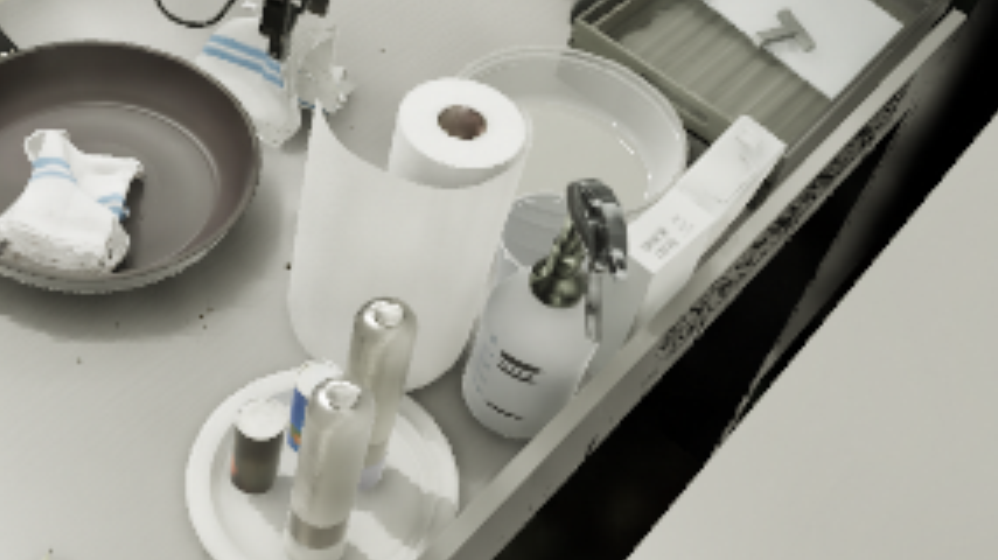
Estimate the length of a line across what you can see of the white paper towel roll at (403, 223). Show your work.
True size ≈ 17.1 cm
Edges: (301, 191), (493, 253)
Size in pixels = √((493 − 301)² + (253 − 191)²) = 202 px
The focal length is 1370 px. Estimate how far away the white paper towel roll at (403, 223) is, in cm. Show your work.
Depth = focal length × true size / size in pixels = 1370 × 17.1 / 202 = 116.0 cm
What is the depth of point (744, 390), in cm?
224.1
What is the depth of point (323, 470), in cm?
101.0
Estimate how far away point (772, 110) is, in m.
1.568
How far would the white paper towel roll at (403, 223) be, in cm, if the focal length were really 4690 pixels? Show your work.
Depth = focal length × true size / size in pixels = 4690 × 17.1 / 202 = 397.0 cm
